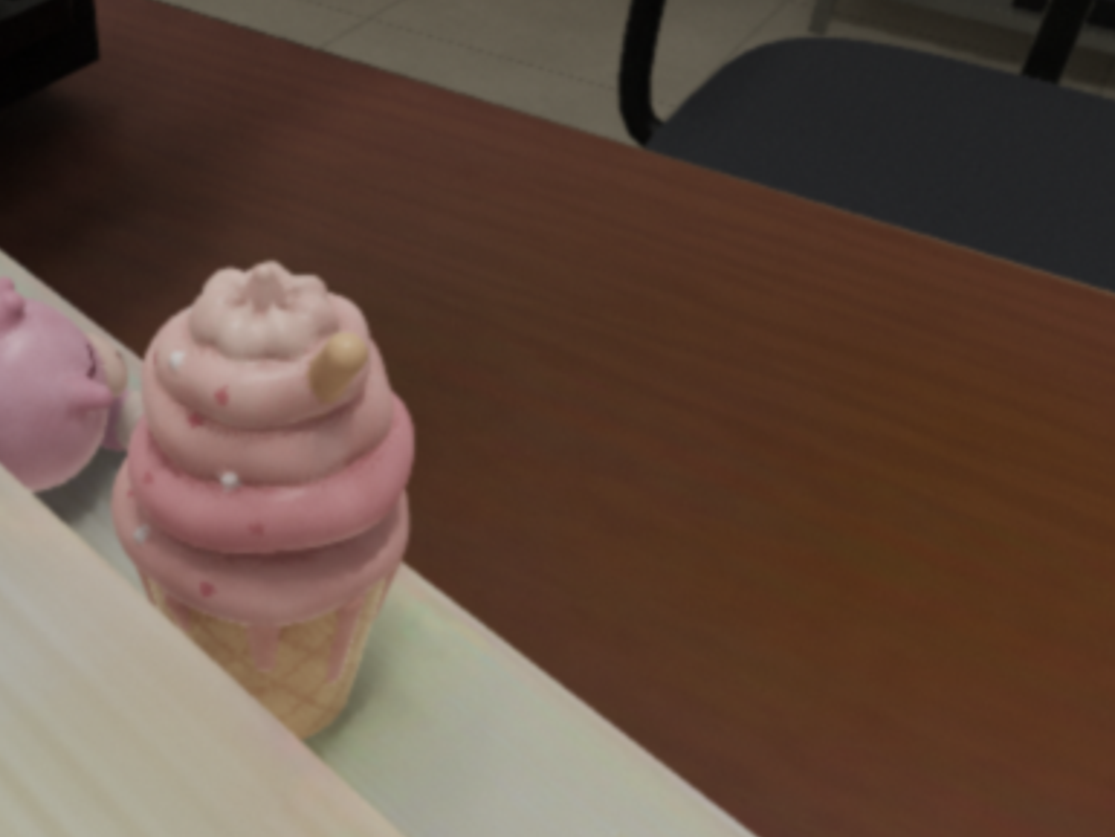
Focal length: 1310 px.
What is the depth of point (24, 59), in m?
0.394
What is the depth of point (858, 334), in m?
0.360
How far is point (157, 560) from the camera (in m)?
0.157
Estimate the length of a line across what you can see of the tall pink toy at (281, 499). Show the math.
True size ≈ 3.6 cm
Endpoints: (124, 462), (408, 529)
Size in pixels = √((408 − 124)² + (529 − 462)²) = 292 px
